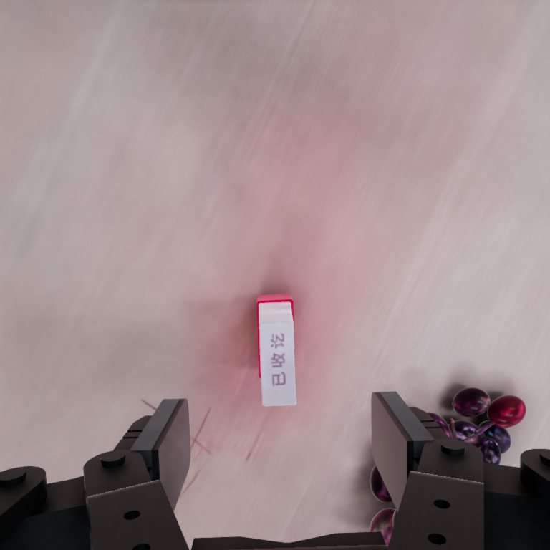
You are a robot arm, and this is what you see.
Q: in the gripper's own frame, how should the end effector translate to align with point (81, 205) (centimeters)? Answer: Adjust 9.8 cm to the left and 7.1 cm up.
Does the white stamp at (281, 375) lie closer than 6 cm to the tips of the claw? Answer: Yes
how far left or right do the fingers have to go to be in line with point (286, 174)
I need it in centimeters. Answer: 0.5 cm to the right or so.
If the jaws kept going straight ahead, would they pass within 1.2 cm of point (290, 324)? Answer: No
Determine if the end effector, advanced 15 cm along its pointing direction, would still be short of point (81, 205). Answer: No
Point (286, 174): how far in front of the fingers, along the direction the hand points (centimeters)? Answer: 10.8 cm or so.
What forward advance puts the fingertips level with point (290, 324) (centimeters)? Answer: About 4.3 cm.
